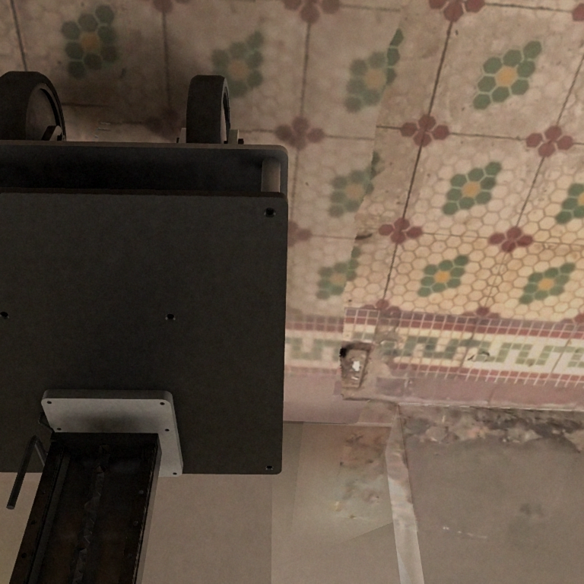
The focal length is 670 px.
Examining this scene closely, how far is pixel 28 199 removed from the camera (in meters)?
0.671

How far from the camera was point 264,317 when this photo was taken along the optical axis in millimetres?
790

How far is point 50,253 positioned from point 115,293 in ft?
0.274

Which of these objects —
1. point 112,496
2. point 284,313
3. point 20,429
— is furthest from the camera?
point 20,429

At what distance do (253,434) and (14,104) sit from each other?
0.545 m

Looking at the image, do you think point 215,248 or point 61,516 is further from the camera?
point 61,516

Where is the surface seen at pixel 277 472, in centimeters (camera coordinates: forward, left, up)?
(102.5, 2.2, -27.8)

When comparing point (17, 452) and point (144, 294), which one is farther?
point (17, 452)

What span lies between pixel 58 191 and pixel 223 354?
0.940 ft

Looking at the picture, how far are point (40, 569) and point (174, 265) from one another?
0.396m

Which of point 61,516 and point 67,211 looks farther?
point 61,516

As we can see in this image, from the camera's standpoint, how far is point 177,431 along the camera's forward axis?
3.103 feet

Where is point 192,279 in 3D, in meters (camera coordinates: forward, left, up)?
(0.747, 0.111, 0.014)

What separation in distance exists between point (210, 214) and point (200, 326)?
170mm

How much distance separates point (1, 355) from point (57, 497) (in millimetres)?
193

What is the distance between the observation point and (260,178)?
76.2 centimetres

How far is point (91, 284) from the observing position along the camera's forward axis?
75.1 centimetres

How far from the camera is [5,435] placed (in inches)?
37.52

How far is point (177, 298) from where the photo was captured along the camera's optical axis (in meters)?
0.768

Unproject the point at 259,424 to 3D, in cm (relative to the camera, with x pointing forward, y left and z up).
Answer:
(93.9, 4.6, -18.7)

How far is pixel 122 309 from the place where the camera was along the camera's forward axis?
77.9 cm

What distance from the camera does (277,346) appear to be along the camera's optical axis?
82.5cm

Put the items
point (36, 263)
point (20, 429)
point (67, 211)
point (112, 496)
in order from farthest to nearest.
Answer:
point (20, 429) → point (112, 496) → point (36, 263) → point (67, 211)
